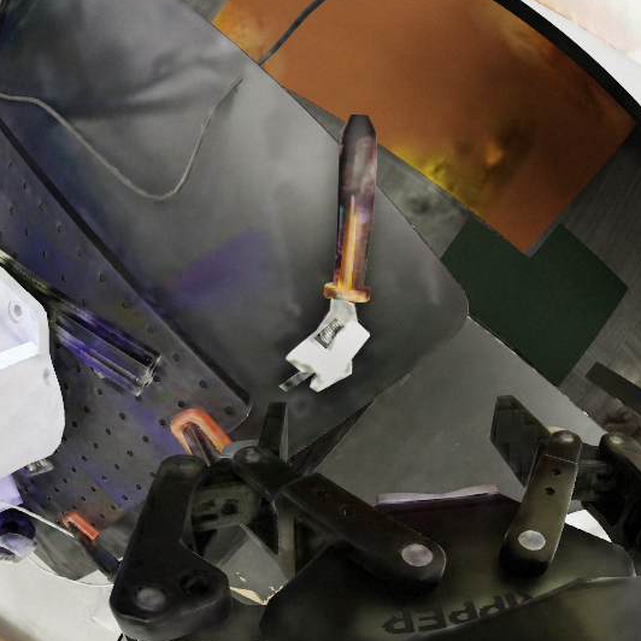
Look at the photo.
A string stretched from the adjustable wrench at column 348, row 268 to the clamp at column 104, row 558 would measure 14.4 inches.
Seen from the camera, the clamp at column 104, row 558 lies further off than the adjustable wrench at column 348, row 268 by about 3.4 inches.
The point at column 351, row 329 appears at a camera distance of 9.5 inches.
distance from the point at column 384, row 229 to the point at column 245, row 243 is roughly 3.4 inches
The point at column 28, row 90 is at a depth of 8.7 inches.
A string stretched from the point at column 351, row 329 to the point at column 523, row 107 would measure 37.1 inches.
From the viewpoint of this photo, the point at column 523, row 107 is 32.7 inches away.
